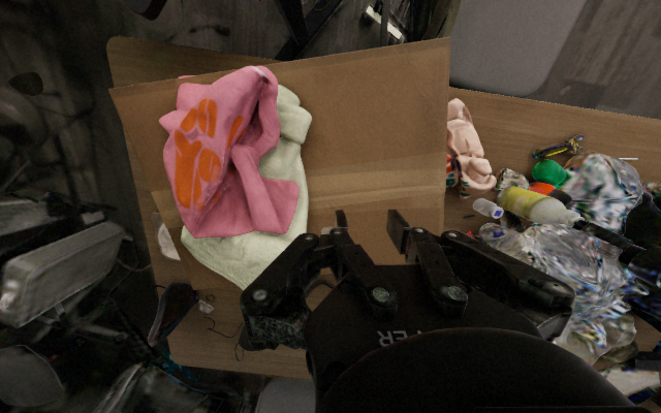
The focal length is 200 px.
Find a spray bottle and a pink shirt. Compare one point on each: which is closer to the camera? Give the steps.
Spray bottle: pixel (518, 200), depth ≈ 50.7 cm
Pink shirt: pixel (199, 175), depth ≈ 22.8 cm
Comparison: 22.8 < 50.7
Answer: pink shirt
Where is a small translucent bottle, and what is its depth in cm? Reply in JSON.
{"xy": [493, 212], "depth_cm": 51.6}
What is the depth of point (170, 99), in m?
0.273
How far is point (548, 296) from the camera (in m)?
0.077
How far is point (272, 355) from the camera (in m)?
0.830
